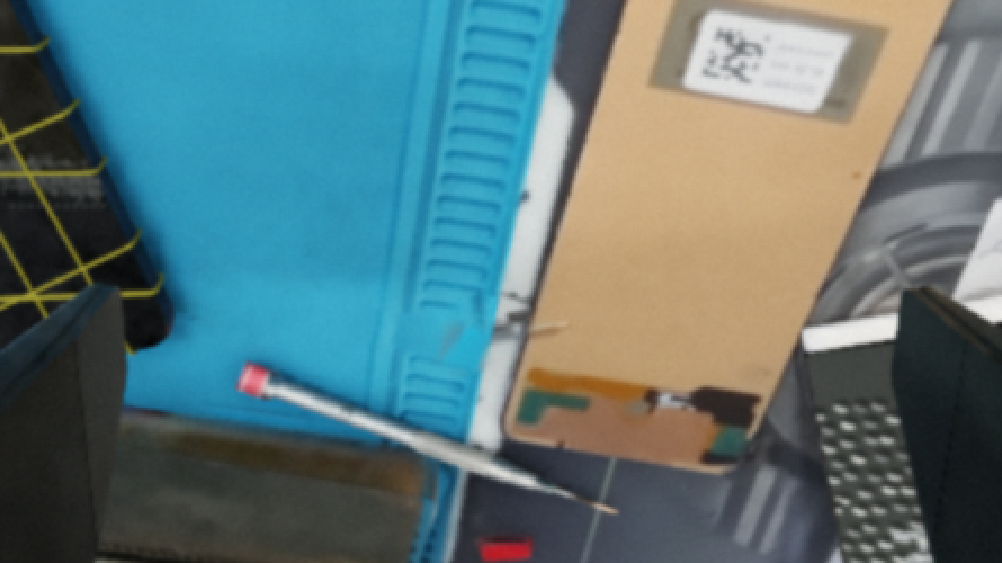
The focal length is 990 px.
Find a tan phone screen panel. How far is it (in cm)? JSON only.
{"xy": [719, 32], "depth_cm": 24.6}
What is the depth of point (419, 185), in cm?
27.3
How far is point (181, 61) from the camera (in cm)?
25.7
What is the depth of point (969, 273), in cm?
28.0
